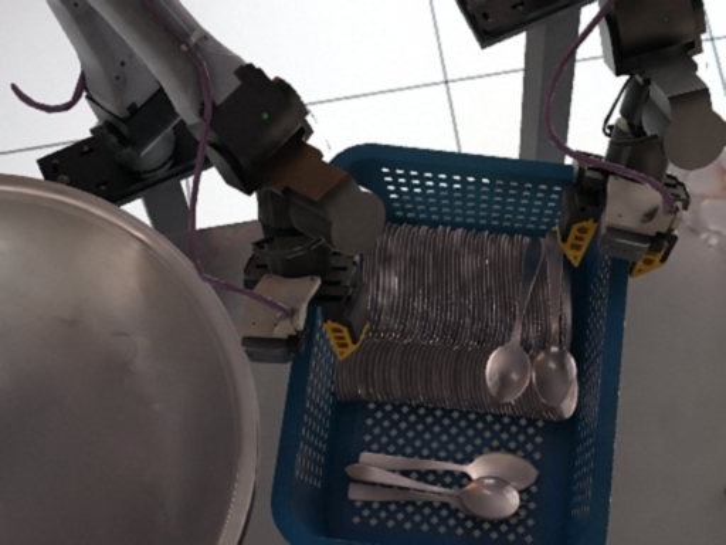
Q: What distance separates pixel x=160, y=417 from the camera (m)?
A: It's 1.76 m away.
Q: What's the range from the camera to the tablespoon near x=373, y=362 (m)?
A: Estimated at 1.75 m.
Q: distance from camera to pixel x=19, y=523 (m)?
A: The camera is 1.74 m from pixel x=19, y=523.
Q: Find the distance between pixel x=87, y=311 and the tablespoon near x=373, y=362. In m, please.
A: They're about 0.28 m apart.
